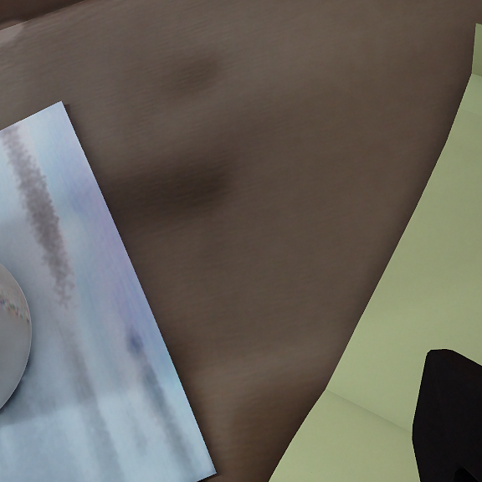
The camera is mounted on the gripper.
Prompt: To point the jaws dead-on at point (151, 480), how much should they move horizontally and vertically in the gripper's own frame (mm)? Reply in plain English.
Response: The sideways and vertical offset from the gripper's axis to point (151, 480) is 3 mm to the left and 127 mm down.

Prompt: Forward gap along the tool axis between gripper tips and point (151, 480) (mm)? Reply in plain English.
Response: The gripper's remaining advance to be level with point (151, 480) is 113 mm.

